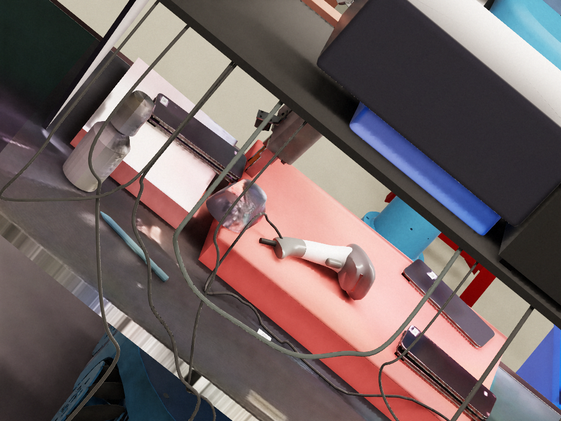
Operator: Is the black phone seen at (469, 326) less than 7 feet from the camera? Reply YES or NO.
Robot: NO
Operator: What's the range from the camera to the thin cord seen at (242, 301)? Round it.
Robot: Roughly 11 feet
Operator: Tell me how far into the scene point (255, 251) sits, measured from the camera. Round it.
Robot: Roughly 11 feet
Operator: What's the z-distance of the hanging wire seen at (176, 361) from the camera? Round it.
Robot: Roughly 10 feet
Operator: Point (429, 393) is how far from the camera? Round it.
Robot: Roughly 11 feet
